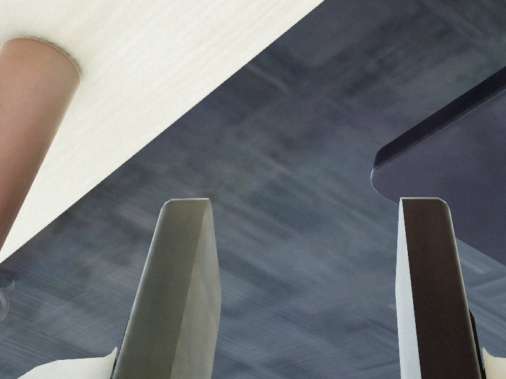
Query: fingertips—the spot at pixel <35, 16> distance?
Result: Roughly 378 mm.
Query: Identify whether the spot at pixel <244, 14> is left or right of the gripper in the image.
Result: Left.
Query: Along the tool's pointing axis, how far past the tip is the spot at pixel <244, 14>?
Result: Roughly 293 mm.
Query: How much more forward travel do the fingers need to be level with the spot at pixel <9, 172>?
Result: Roughly 253 mm.
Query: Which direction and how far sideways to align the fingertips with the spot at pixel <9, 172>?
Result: 166 mm to the left.
